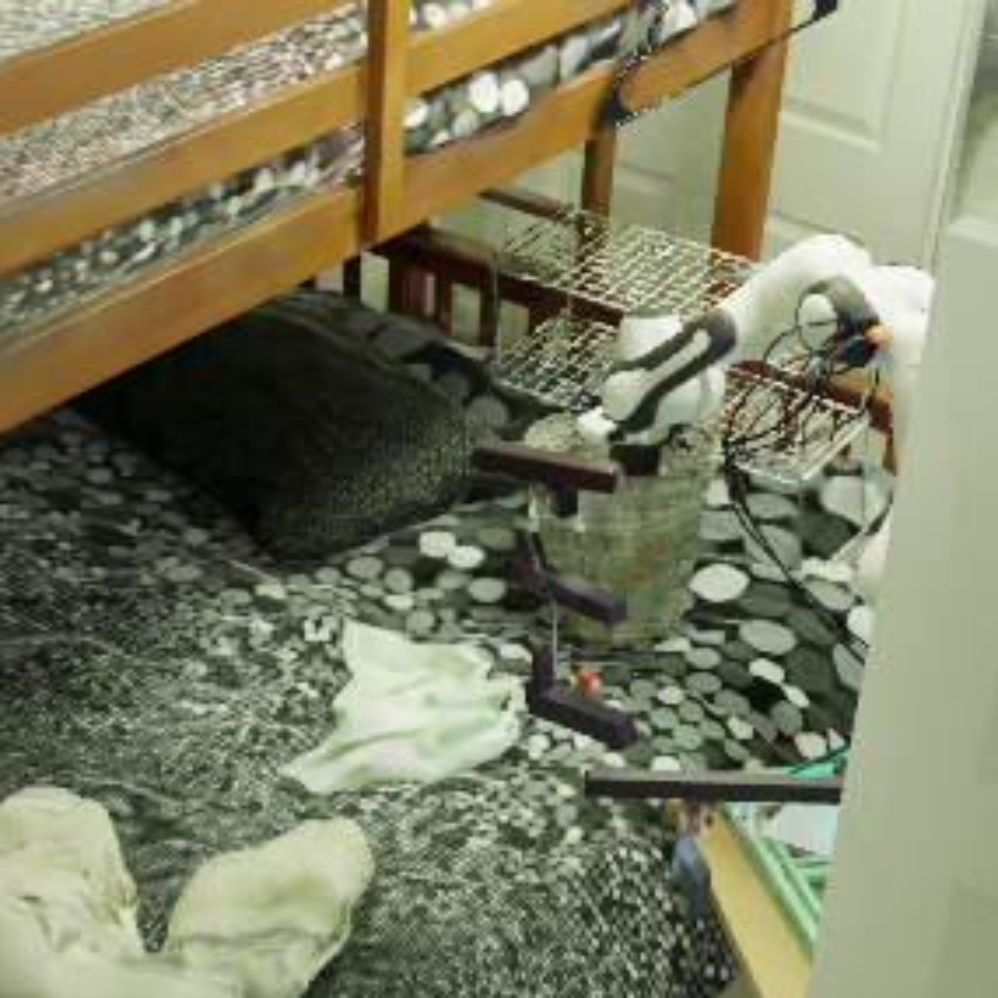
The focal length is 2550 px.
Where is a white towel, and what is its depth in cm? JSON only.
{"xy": [414, 709], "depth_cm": 335.3}
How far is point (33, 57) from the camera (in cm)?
254.6
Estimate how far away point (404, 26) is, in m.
3.026
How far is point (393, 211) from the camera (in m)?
3.160
